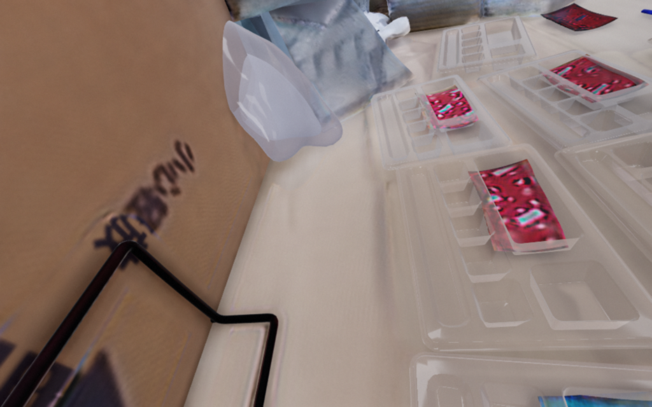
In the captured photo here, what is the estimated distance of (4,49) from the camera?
0.110m

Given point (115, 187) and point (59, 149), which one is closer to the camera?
point (59, 149)

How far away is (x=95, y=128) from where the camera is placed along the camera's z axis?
0.141 meters

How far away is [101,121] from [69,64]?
0.086 ft

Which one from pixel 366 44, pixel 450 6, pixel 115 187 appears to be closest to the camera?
pixel 115 187

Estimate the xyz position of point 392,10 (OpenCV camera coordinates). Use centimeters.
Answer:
(12.0, -35.0, 52.7)

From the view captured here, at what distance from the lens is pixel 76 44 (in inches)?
5.38

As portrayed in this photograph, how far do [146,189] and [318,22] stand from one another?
0.256m

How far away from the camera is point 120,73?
0.519ft

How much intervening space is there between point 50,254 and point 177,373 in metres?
0.100

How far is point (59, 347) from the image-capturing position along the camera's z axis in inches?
4.26

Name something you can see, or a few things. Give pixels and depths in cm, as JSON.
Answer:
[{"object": "clear tray", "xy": [564, 105], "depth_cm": 24.6}]

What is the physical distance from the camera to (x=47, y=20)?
125mm

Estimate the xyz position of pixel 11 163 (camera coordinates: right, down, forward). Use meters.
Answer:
(-0.116, -0.015, 0.107)

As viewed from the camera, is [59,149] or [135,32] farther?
[135,32]

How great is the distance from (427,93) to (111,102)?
0.995ft

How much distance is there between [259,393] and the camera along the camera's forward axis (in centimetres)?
16.2

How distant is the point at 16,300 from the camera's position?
0.340 ft
